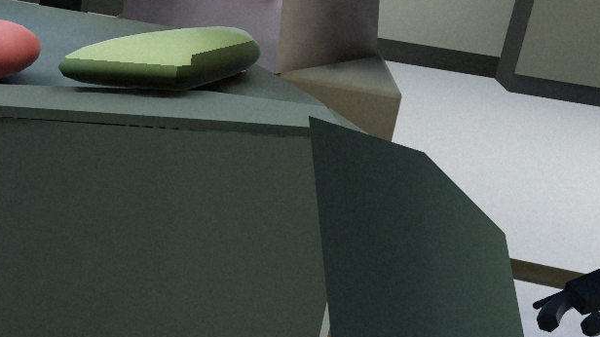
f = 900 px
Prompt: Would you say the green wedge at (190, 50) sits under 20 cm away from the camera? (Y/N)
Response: N

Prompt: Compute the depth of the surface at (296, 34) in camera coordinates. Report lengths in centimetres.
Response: 86.4 cm

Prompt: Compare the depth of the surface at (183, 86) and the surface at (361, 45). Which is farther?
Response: The surface at (361, 45)

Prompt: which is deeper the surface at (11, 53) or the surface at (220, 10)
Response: The surface at (220, 10)

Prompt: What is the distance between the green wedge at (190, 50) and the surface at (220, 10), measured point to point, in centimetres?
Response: 39.0 cm

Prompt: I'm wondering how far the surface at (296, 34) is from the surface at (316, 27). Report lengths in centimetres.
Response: 3.9 cm

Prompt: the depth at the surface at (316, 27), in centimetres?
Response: 89.6 cm

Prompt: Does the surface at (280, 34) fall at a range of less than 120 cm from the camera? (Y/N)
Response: Y

